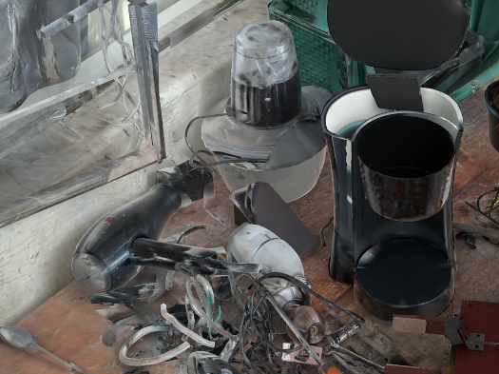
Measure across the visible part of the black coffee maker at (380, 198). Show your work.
Actual size ≈ 16.1 cm
Endpoints: (333, 198), (452, 199)
Apparent size = √((452 − 333)² + (199 − 198)²) = 119 px
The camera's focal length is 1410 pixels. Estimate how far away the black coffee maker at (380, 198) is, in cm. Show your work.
Depth = focal length × actual size / apparent size = 1410 × 16.1 / 119 = 190.8 cm
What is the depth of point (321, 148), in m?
2.079
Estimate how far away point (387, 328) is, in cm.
193.5
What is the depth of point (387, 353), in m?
1.880
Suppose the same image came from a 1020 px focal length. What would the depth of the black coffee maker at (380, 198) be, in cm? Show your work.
Depth = focal length × actual size / apparent size = 1020 × 16.1 / 119 = 138.0 cm
